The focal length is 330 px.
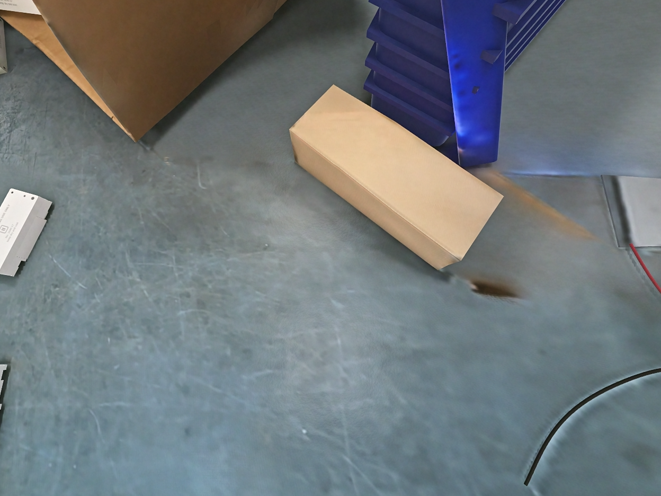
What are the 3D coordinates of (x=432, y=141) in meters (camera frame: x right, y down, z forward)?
(0.122, -0.128, 0.398)

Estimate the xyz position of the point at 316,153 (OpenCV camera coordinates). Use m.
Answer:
(-0.014, -0.099, 0.347)

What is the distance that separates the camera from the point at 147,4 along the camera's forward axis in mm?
290

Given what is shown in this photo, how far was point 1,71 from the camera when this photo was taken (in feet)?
1.491

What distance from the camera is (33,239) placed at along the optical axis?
39.5 cm

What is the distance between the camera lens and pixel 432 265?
37.8 centimetres

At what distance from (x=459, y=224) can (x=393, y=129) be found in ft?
0.391

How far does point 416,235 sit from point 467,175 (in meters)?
0.077

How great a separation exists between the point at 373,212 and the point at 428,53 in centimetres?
15.6

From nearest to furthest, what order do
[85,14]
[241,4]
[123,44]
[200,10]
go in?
[85,14]
[123,44]
[200,10]
[241,4]

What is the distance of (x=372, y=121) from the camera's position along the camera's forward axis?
347 mm

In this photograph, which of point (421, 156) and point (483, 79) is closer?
point (483, 79)

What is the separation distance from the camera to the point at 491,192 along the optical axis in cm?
32.4

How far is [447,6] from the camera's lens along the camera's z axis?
22.5cm

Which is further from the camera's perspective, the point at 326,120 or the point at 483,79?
the point at 326,120

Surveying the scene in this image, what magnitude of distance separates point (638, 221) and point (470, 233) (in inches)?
9.15

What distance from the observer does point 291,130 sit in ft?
1.141
